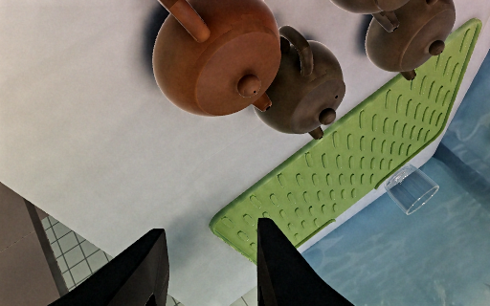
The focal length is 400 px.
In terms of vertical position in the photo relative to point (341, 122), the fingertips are further down.
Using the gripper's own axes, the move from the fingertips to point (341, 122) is 11.5 centimetres right, 11.5 centimetres down and 33.5 centimetres forward.
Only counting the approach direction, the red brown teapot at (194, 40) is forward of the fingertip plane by 13.5 centimetres.
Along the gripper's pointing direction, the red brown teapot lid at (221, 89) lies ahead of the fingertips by 14.1 centimetres.
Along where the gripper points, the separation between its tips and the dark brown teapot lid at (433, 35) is 25.8 centimetres.
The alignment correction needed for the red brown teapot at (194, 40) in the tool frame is 1.8 centimetres left and 1.8 centimetres up.
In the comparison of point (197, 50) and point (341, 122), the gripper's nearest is point (197, 50).
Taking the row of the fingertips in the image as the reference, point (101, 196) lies above it.
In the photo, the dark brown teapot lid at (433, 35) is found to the right of the gripper.
